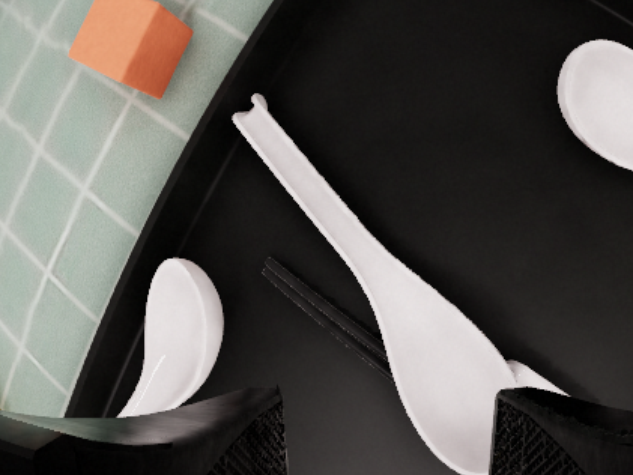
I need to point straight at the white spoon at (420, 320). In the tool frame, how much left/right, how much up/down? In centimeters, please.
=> right by 1.1 centimeters / up by 1.1 centimeters
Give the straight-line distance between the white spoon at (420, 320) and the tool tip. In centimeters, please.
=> 8.4 centimeters
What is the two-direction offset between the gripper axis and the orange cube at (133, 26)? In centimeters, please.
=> left by 9.6 centimeters / up by 11.7 centimeters
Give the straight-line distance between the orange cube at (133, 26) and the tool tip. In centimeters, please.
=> 16.4 centimeters
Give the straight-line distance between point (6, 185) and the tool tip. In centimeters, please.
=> 22.8 centimeters
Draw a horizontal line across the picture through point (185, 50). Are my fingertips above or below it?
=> below
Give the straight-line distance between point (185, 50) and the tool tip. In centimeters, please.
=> 17.5 centimeters
